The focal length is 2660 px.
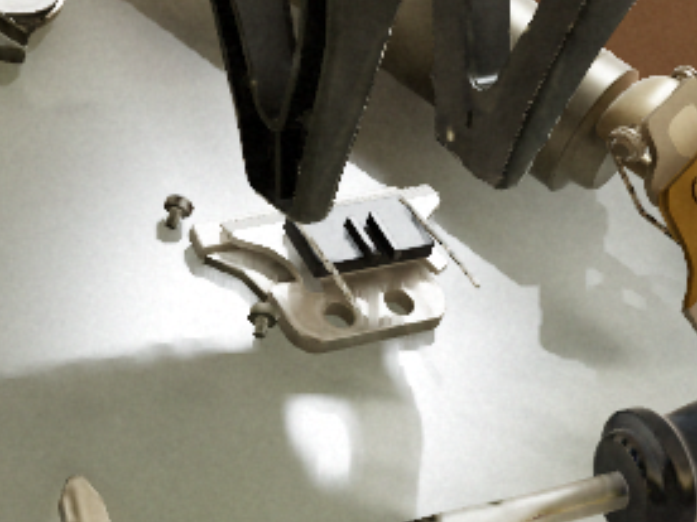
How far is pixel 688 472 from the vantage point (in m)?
0.360

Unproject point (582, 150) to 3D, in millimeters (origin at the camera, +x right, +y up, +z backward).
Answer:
(36, 17, -411)

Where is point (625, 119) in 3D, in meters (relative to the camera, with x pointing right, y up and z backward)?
(0.042, 0.022, -0.404)

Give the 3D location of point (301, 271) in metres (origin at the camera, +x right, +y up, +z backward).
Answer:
(-0.007, -0.001, -0.387)

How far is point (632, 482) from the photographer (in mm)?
364

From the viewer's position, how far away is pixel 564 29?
0.361m

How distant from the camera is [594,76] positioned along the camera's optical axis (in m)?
0.410

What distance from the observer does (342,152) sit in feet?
1.163

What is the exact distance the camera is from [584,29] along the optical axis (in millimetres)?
361

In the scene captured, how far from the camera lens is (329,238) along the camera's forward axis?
0.389 m

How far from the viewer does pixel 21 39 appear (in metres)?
0.406

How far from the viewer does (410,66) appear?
419 mm
